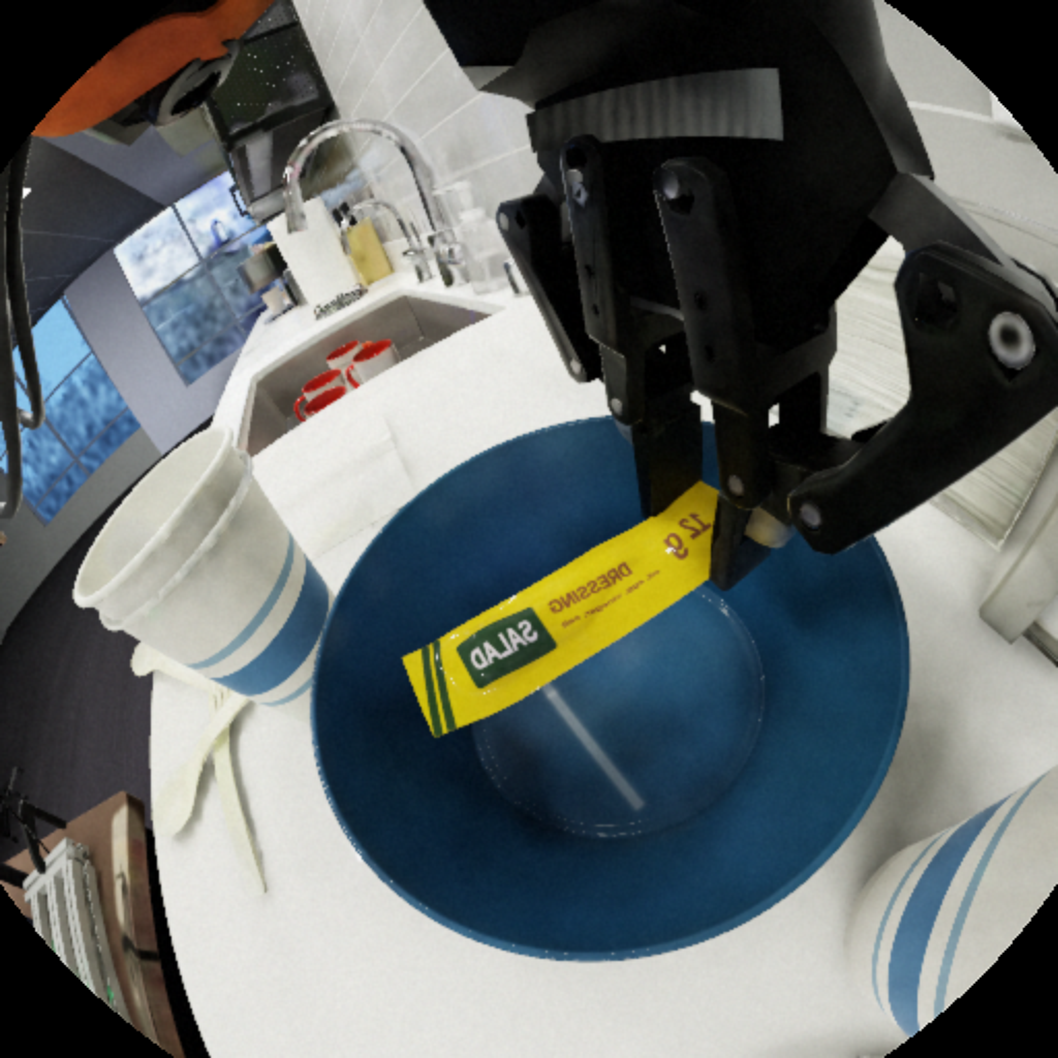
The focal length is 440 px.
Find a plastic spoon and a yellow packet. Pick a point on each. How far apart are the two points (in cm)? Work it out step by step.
Plastic spoon: at (172, 790), depth ~ 16.7 cm
Yellow packet: at (633, 583), depth ~ 12.2 cm
Difference in the image plane ~ 28.0 cm
Depth difference = 16.7 - 12.2 = 4.5 cm
Distance = sqrt(difference in the image plane**2 + depth difference**2) = sqrt(28.0**2 + 4.5**2) = 28.4 cm
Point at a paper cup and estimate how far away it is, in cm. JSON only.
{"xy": [205, 480], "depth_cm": 10.7}
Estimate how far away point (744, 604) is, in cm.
15.7
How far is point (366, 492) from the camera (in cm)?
30.1
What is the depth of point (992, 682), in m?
0.10
